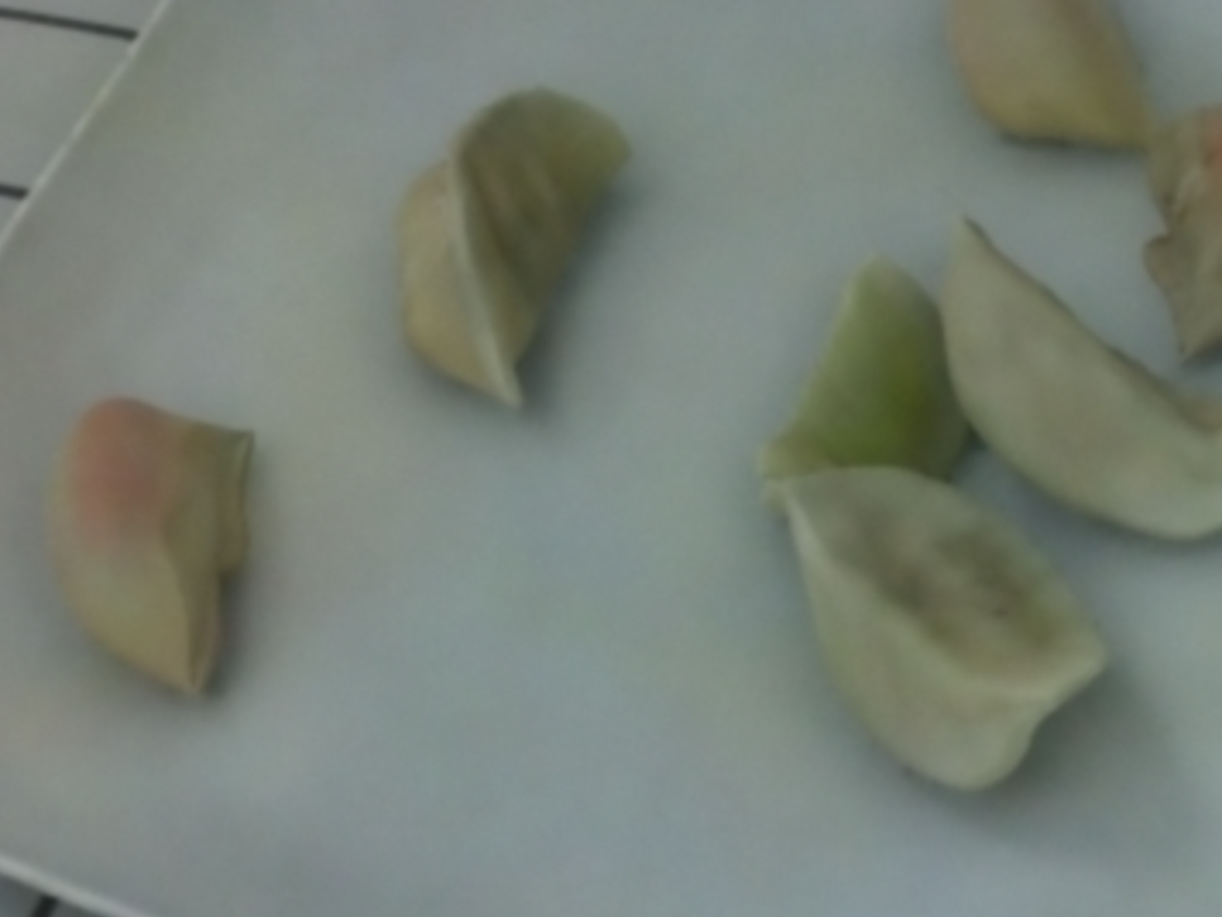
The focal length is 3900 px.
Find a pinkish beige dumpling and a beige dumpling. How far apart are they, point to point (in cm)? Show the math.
Pinkish beige dumpling: at (149, 547), depth ≈ 52.3 cm
Beige dumpling: at (955, 647), depth ≈ 50.0 cm
Gap in the image plane ≈ 10.8 cm
Depth gap = 52.3 - 50.0 = 2.3 cm
Distance = sqrt(gap in the image plane^2 + depth gap^2) = sqrt(10.8^2 + 2.3^2) = 11.0 cm
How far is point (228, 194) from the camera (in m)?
0.599
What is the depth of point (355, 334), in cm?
57.5
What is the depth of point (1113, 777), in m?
0.515
